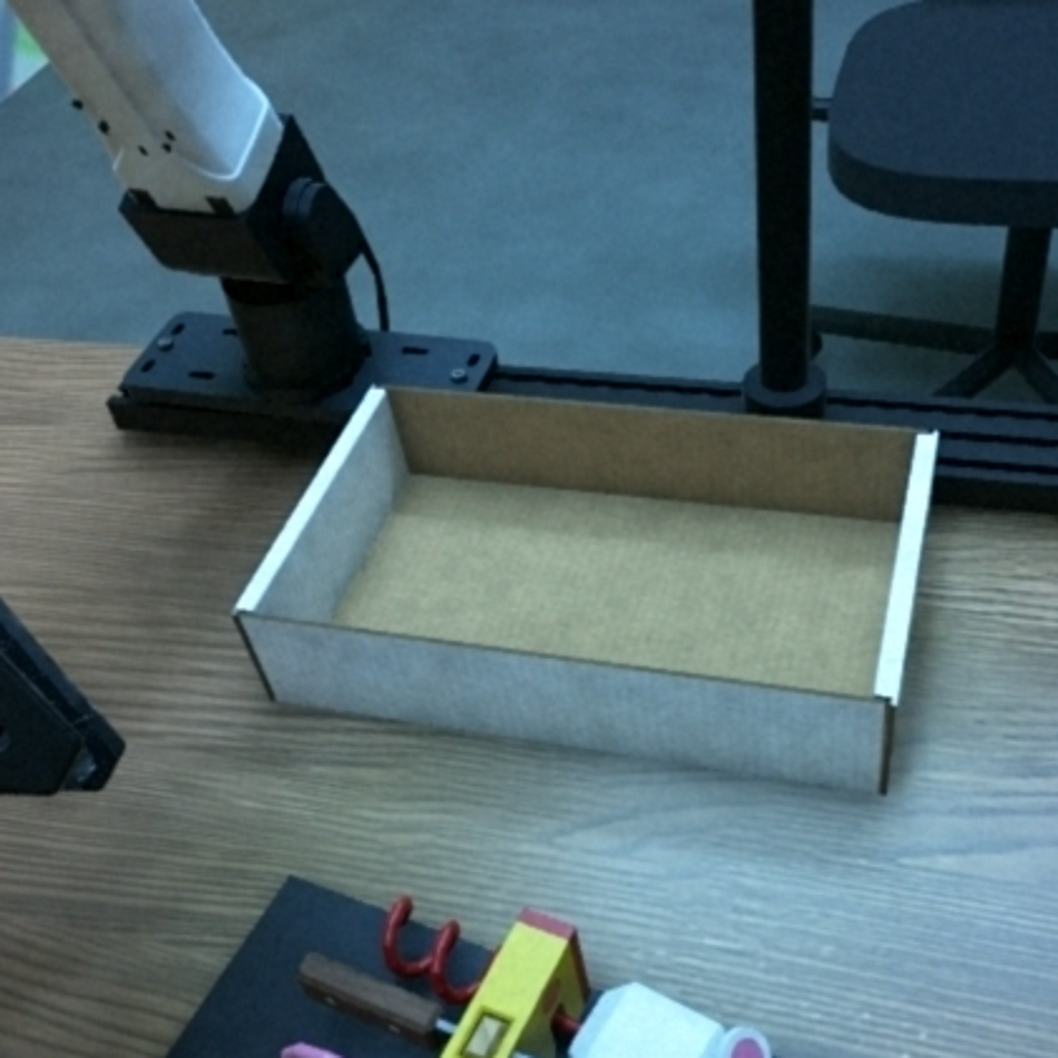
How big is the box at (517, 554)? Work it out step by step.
Physical span ≈ 28.0 cm
Opposite edges: (289, 520), (914, 614)
Span in the image = √((914 − 289)² + (614 − 520)²) = 632 px
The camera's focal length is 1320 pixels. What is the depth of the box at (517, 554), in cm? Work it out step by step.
Distance from the camera = focal length × physical span ÷ span in the image = 1320 × 28.0 ÷ 632 = 58.5 cm
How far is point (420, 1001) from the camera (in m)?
0.44
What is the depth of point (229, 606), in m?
0.65
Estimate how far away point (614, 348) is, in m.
2.04
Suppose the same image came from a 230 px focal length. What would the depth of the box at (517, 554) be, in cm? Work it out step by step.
Distance from the camera = focal length × physical span ÷ span in the image = 230 × 28.0 ÷ 632 = 10.2 cm
